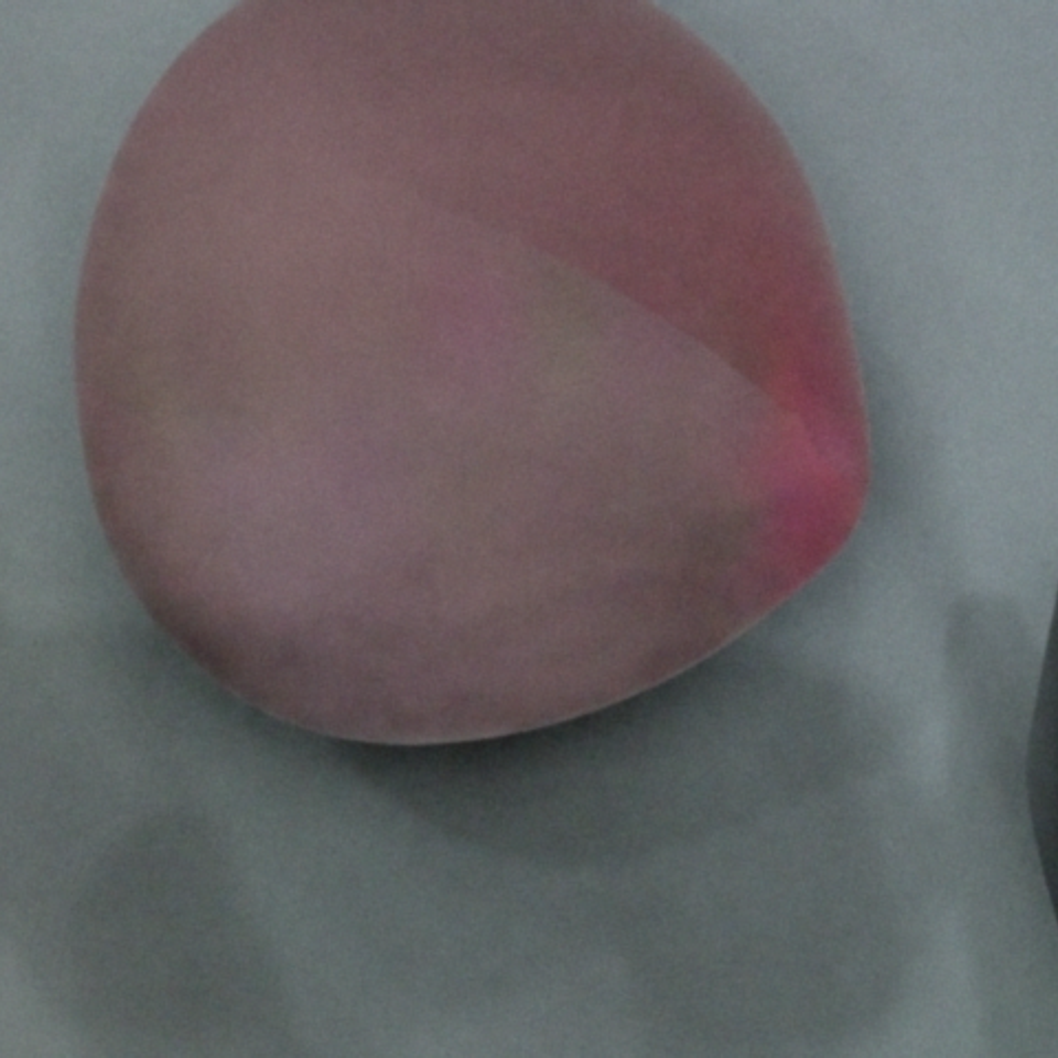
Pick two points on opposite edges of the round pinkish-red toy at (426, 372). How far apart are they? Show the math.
True span ~ 5.8 cm
Edges: (72, 372), (861, 372)
Apparent span = 861 - 72 = 789 px
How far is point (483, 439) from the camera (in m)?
0.110
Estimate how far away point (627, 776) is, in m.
0.154
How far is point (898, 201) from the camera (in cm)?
16.4
